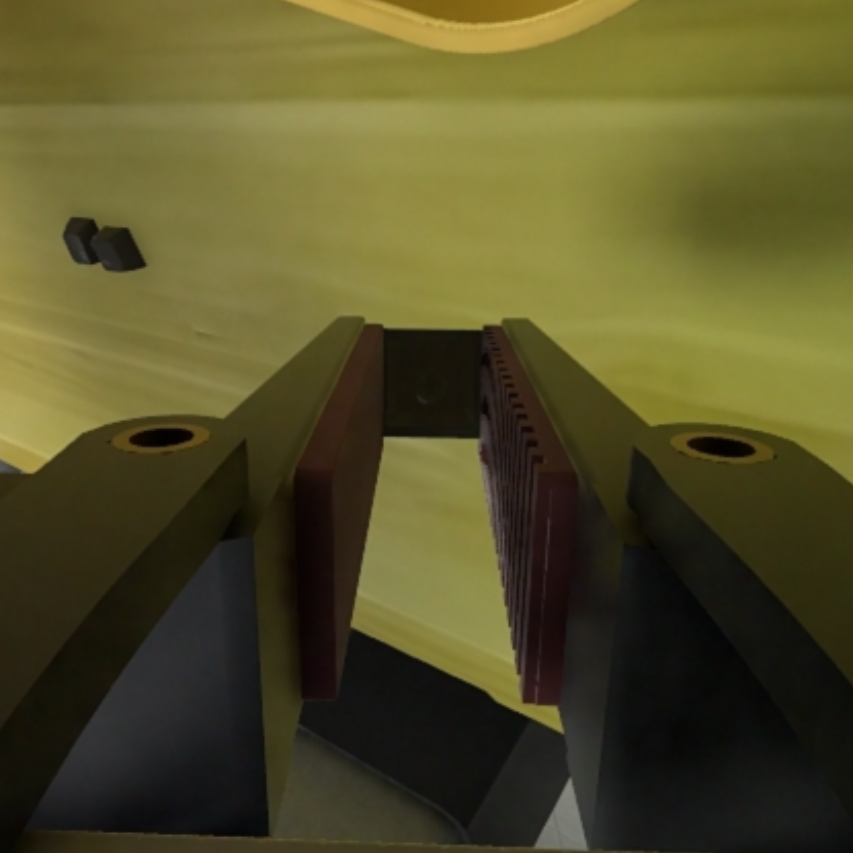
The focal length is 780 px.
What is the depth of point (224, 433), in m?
0.05
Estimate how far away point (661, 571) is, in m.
0.04
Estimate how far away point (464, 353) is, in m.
0.13
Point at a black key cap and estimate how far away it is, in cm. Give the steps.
Pixel: (117, 255)
Edge pixels: (104, 226), (127, 271)
Apparent span = sqrt((127 - 104)^2 + (271 - 226)^2) = 51 px
True span: about 2.0 cm
Distance from the camera = focal length * true span / apparent span = 780 * 2.0 / 51 = 30.6 cm
